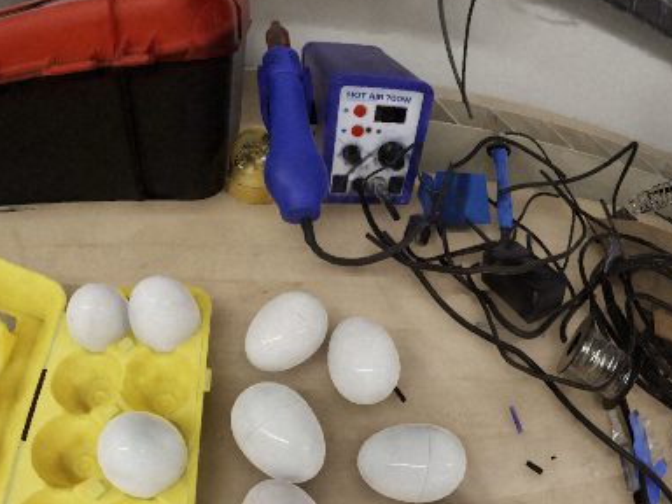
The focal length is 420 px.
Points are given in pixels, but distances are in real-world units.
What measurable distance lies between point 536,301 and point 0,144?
1.699 ft

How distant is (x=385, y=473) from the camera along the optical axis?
0.198 meters

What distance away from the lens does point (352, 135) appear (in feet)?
1.270

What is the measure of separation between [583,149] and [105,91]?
2.272 ft

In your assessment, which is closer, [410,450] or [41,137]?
[410,450]

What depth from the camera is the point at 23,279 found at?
0.242 meters

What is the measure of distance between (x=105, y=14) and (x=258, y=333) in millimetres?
287

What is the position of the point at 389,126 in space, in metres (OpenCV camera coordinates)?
(0.053, -0.117, 0.388)

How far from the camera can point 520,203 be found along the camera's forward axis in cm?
51.5

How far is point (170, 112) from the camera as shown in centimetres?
34.6

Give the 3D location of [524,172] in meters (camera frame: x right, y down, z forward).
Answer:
(0.259, -0.112, 0.539)

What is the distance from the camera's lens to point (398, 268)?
1.234 feet

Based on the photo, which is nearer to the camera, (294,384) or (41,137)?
(294,384)

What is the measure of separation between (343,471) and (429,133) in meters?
0.395

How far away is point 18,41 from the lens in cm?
27.0

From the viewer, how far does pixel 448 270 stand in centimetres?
29.2

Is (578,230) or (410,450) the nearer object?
(410,450)
